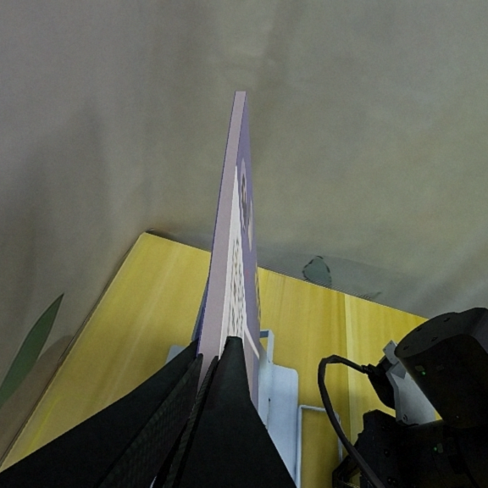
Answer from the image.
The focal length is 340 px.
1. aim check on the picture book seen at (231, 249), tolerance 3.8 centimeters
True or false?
true
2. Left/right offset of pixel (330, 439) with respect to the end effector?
79 millimeters right
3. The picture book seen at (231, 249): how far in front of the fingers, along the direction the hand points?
26 millimeters
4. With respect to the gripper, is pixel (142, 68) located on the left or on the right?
left
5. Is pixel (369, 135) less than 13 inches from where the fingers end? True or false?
false
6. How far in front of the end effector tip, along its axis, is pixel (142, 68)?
265 millimeters
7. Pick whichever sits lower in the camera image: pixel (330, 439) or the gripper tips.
pixel (330, 439)
